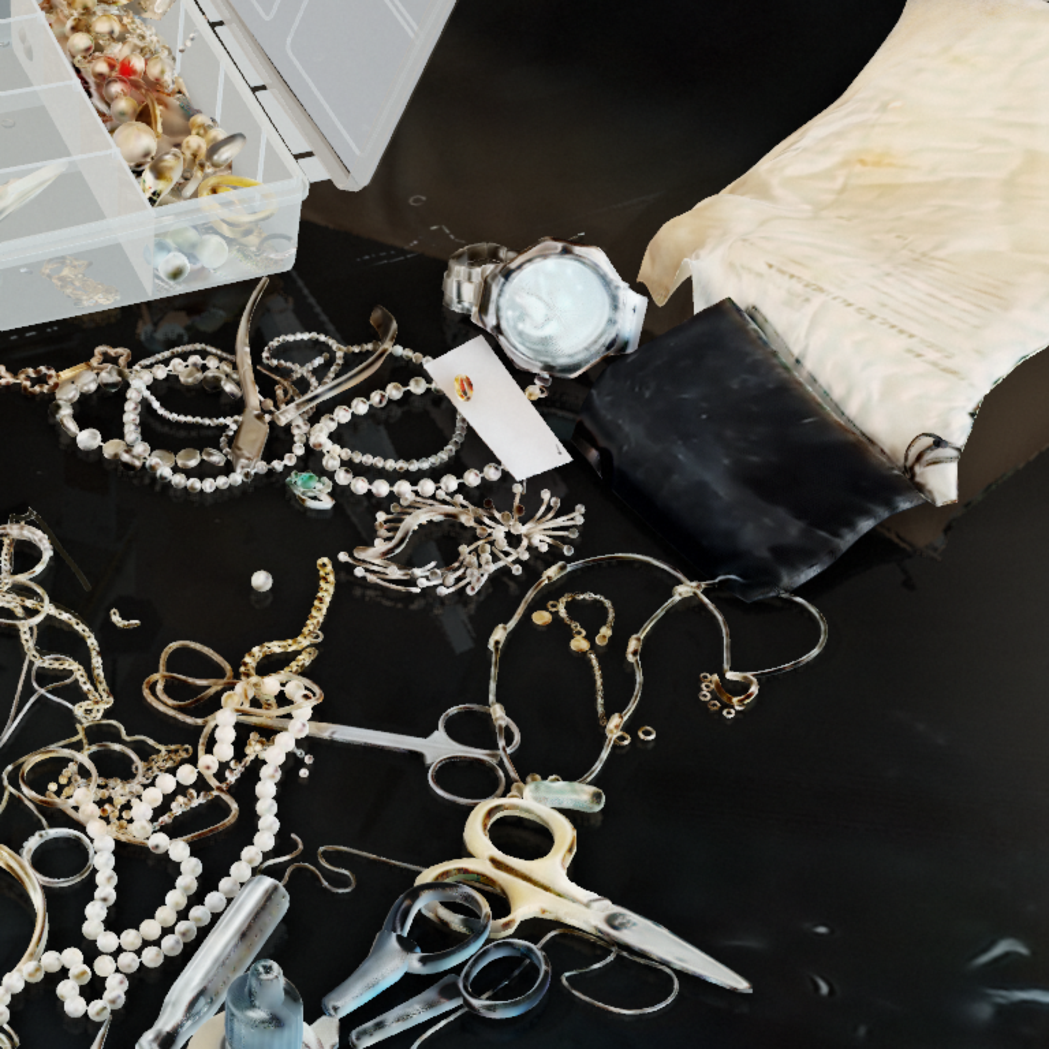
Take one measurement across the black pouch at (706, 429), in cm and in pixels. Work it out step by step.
Real size ≈ 11.3 cm
Edge pixels: (609, 365), (863, 533)
Size in the image = √((863 - 609)² + (533 - 365)²) = 305 px
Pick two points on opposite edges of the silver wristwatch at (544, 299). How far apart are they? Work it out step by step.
Real size ≈ 5.0 cm
Edge pixels: (502, 349), (591, 245)
Size in the image = √((591 - 502)² + (349 - 245)²) = 137 px
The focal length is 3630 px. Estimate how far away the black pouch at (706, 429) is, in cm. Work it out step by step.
Distance from the camera = focal length · real size / size in the image = 3630 · 11.3 / 305 = 134.5 cm
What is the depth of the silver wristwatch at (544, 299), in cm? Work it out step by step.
Distance from the camera = focal length · real size / size in the image = 3630 · 5.0 / 137 = 132.5 cm
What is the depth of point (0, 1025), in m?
1.09
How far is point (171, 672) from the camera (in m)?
1.21
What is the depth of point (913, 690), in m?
1.23
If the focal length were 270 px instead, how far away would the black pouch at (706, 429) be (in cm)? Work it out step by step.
Distance from the camera = focal length · real size / size in the image = 270 · 11.3 / 305 = 10.0 cm
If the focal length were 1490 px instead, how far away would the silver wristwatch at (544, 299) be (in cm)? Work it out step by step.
Distance from the camera = focal length · real size / size in the image = 1490 · 5.0 / 137 = 54.4 cm
